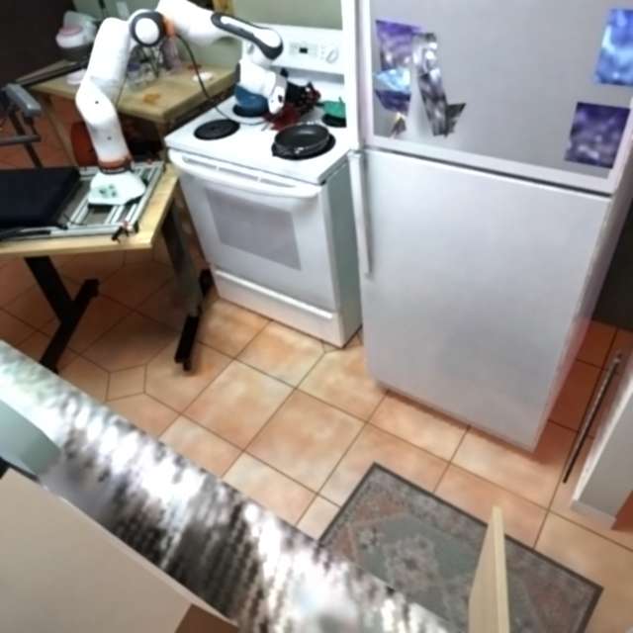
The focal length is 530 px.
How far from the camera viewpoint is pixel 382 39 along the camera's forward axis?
122.8 centimetres

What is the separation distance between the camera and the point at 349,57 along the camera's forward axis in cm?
127.4

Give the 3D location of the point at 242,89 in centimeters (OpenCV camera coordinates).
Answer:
(-30.1, -92.7, 214.5)

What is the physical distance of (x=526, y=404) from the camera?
1716 millimetres

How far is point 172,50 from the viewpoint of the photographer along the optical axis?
8.505 ft

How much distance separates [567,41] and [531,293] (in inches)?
25.01

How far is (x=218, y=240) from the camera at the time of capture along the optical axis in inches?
94.26

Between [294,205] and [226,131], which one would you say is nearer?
[294,205]

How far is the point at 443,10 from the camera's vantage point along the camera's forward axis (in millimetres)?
1112

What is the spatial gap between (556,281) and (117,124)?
1.534 metres

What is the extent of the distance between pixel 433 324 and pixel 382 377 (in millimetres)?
440

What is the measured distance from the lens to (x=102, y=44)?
5.692 ft

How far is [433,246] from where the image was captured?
1529 millimetres

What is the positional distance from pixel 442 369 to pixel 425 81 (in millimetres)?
982

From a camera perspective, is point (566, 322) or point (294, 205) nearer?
point (566, 322)

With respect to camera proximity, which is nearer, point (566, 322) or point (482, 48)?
point (482, 48)

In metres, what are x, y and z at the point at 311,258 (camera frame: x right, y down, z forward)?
(-0.022, -0.230, 2.085)
